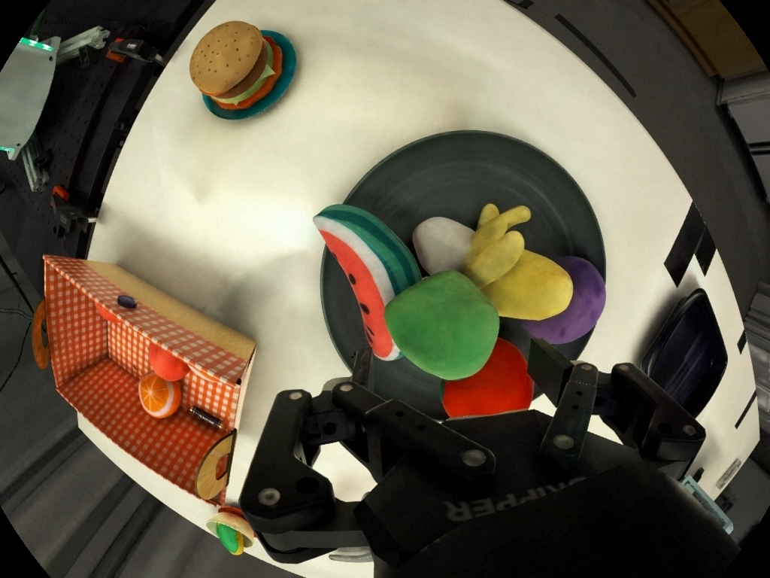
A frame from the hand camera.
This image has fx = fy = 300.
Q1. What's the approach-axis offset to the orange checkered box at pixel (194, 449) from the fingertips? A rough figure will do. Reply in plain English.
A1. 5 cm from the fingertips.

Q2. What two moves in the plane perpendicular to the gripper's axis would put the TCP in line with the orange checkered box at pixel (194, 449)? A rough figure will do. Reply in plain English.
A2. Move 25 cm left and 16 cm down.

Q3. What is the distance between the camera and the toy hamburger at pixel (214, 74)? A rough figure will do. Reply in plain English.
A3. 17 cm.

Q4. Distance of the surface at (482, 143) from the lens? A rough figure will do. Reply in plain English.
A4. Its depth is about 21 cm.

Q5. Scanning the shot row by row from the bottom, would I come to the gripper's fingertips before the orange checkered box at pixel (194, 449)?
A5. No.

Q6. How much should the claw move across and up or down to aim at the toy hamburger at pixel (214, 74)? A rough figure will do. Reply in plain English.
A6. Shift 17 cm left and 19 cm up.

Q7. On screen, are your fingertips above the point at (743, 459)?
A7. Yes.

